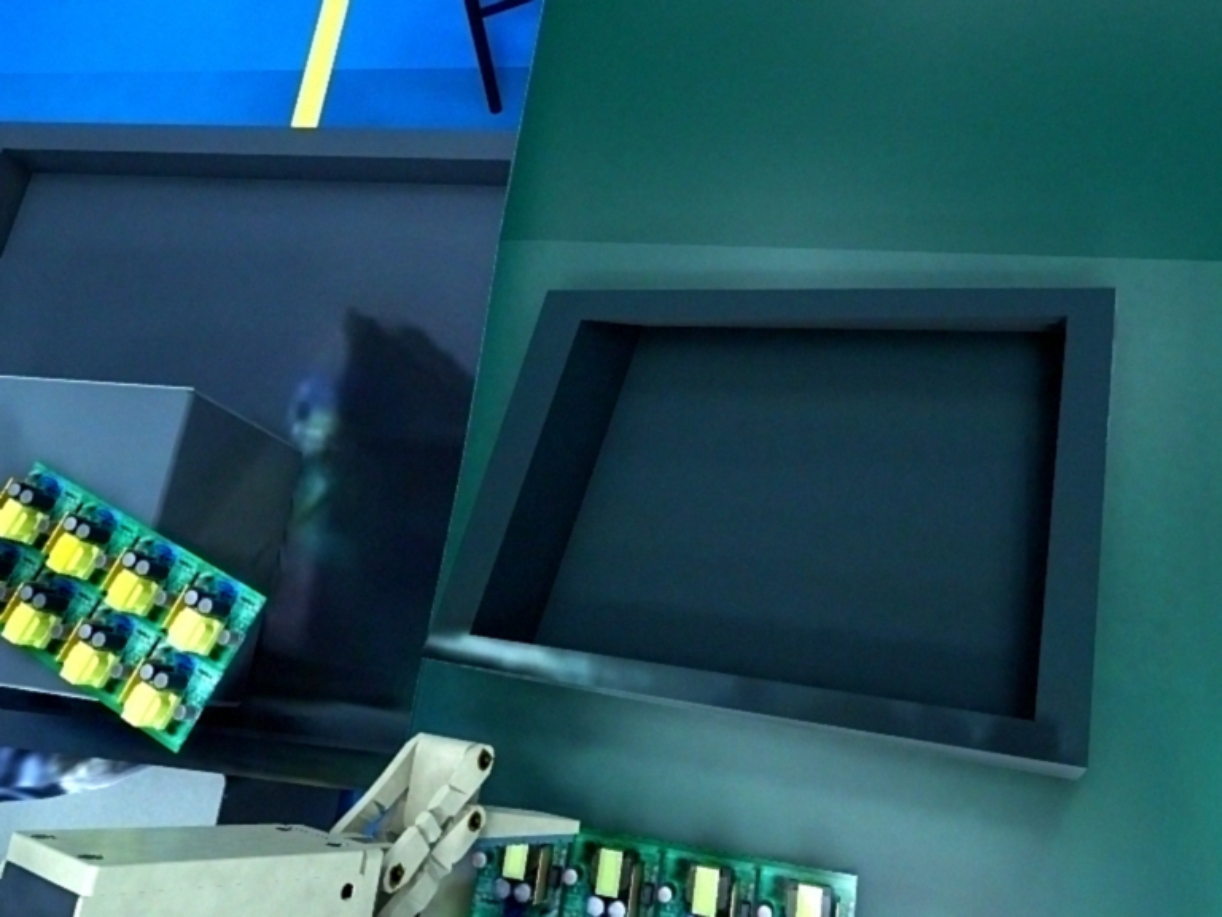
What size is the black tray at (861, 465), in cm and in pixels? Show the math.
Physical span ≈ 24.3 cm
Opposite edges: (477, 492), (1100, 534)
Apparent span = √((1100 − 477)² + (534 − 492)²) = 624 px
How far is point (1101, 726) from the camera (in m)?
0.363
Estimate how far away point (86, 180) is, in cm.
65.0
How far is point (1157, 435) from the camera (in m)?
0.389
